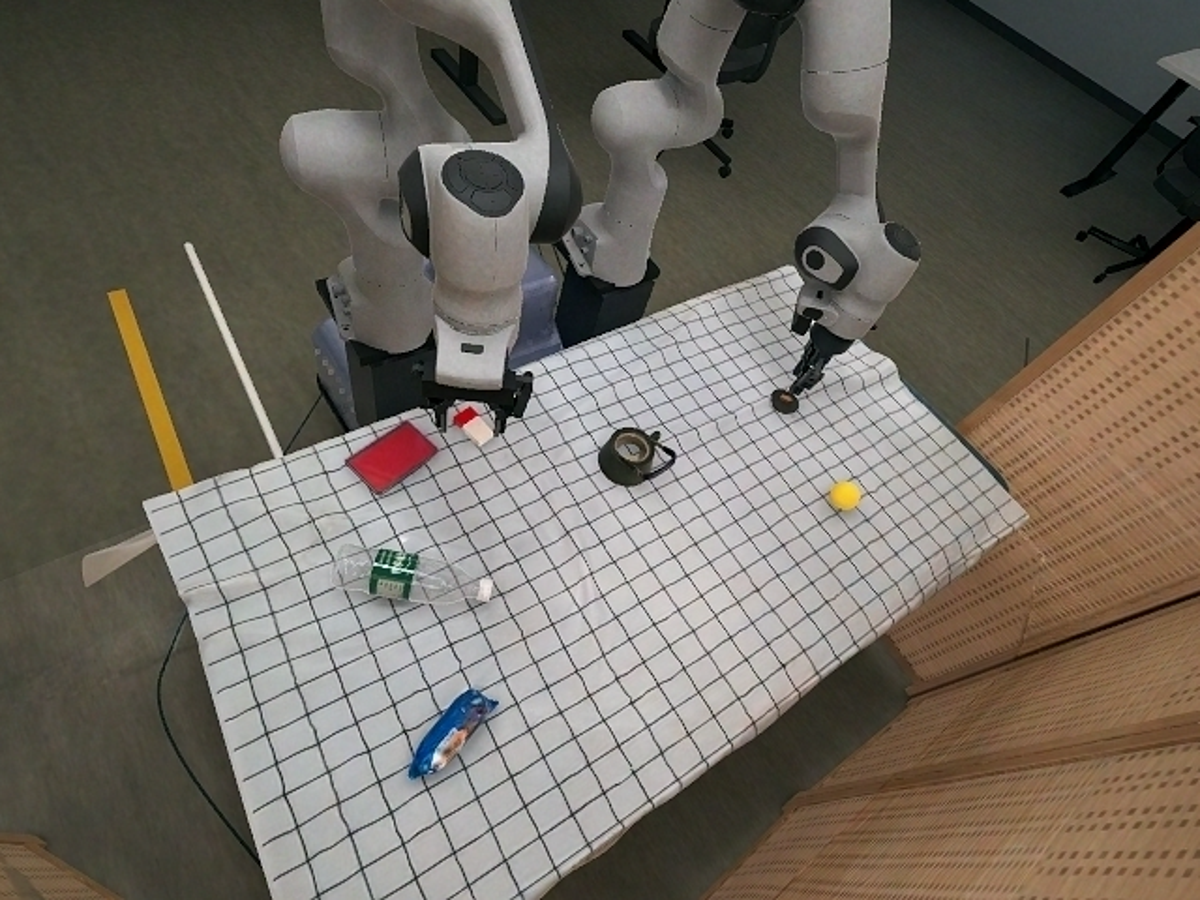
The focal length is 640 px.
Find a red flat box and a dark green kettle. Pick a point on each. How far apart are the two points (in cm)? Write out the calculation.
Red flat box: at (396, 452), depth ≈ 102.2 cm
Dark green kettle: at (642, 467), depth ≈ 106.9 cm
Gap across the image ≈ 39.5 cm
Depth gap = 106.9 - 102.2 = 4.7 cm
Total distance = √(gap across the image² + depth gap²) = √(39.5² + 4.7²) = 39.8 cm
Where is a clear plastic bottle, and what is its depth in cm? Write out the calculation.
Position in the image: (385, 565)
Edge pixels: (331, 563), (479, 590)
Apparent size = √((479 - 331)² + (590 - 563)²) = 150 px
Real size ≈ 19.8 cm
Depth = focal length × real size / apparent size = 640 × 19.8 / 150 = 84.5 cm
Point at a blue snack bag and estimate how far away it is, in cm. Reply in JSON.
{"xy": [435, 743], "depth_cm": 79.0}
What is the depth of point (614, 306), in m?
1.40
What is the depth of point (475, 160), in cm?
54.1
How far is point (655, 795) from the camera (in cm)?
84.2
